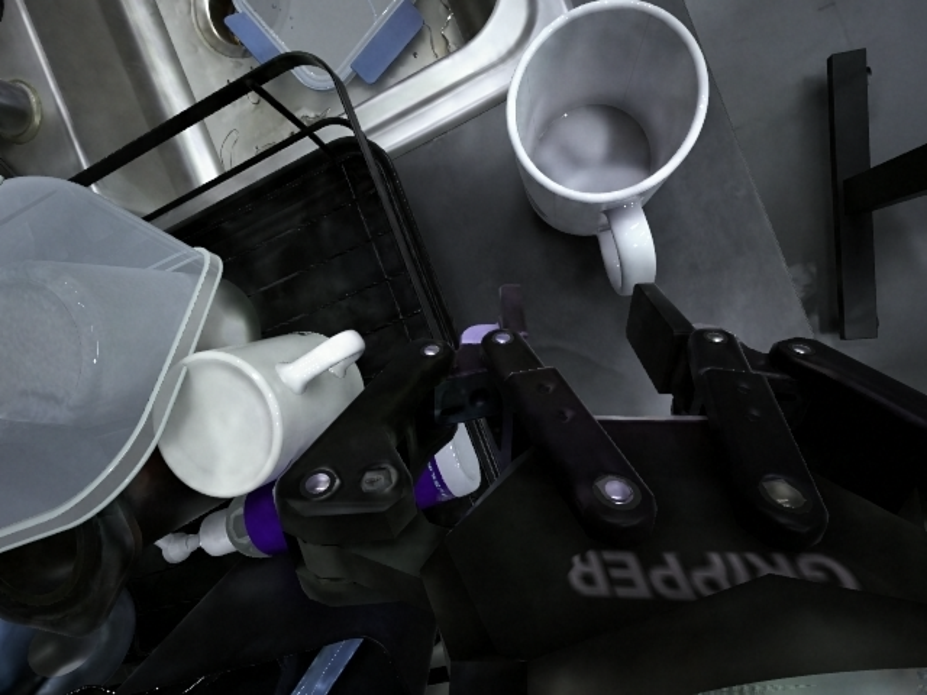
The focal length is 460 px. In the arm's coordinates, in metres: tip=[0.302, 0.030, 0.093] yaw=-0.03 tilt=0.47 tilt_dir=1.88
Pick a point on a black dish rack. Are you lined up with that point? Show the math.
Black dish rack: at (397, 232)
Where the gripper would land: (566, 306)
Gap right in the image ~ -0.077 m
Gap up in the image ~ 0.034 m
Image right, in the arm's axes = (cos(yaw), sin(yaw)) = (cos(-0.03), sin(-0.03)) = (1.000, -0.030)
Image up, in the arm's axes = (-sin(yaw), cos(yaw)) = (0.030, 1.000)
Move = gap right * image right + gap up * image up = -0.077 * (1.000, -0.030) + 0.034 * (0.030, 1.000) = (-0.076, 0.036) m
New position = tip + move = (0.302, 0.030) + (-0.076, 0.036) = (0.226, 0.066) m
Length of the move = sqrt((-0.076)**2 + 0.036**2) = 0.084 m
Lined up (within 0.02 m)? 0.084 >= 0.02, so no
